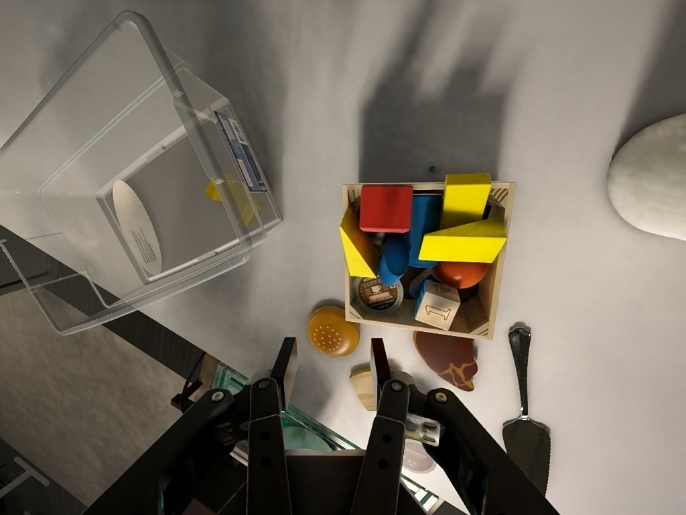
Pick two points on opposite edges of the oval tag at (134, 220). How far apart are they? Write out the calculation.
Real size ≈ 14.5 cm
Endpoints: (117, 180), (157, 274)
Size in the image = √((157 - 117)² + (274 - 180)²) = 102 px
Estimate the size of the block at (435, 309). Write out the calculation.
Real size ≈ 4.0 cm
Endpoints: (430, 325), (444, 285)
Size in the image = √((444 - 430)² + (325 - 285)²) = 42 px
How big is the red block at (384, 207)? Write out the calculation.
Real size ≈ 3.9 cm
Endpoints: (360, 207), (411, 209)
Size in the image = √((411 - 360)² + (209 - 207)²) = 51 px
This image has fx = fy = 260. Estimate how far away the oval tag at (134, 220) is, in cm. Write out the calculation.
Depth = focal length × real size / size in the image = 260 × 14.5 / 102 = 37.0 cm
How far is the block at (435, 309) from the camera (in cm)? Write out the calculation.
Depth = focal length × real size / size in the image = 260 × 4.0 / 42 = 24.8 cm
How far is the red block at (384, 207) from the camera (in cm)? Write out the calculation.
Depth = focal length × real size / size in the image = 260 × 3.9 / 51 = 19.9 cm
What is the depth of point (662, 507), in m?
0.281
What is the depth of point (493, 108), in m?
0.230
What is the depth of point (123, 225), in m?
0.395
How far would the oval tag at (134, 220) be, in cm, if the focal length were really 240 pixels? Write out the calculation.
Depth = focal length × real size / size in the image = 240 × 14.5 / 102 = 34.1 cm
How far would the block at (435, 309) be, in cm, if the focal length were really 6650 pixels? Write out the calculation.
Depth = focal length × real size / size in the image = 6650 × 4.0 / 42 = 633.3 cm
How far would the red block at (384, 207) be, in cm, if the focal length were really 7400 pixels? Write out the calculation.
Depth = focal length × real size / size in the image = 7400 × 3.9 / 51 = 565.9 cm
